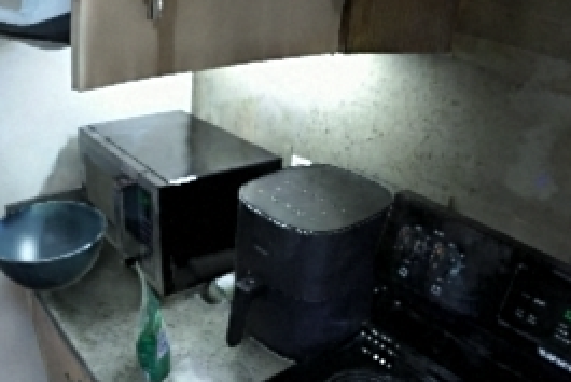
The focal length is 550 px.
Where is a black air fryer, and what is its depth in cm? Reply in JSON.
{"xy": [300, 225], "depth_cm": 92.2}
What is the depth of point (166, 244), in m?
1.077
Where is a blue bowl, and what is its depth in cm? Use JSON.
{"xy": [50, 234], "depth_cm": 122.6}
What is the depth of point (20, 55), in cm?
109.8
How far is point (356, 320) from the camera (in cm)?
106.5
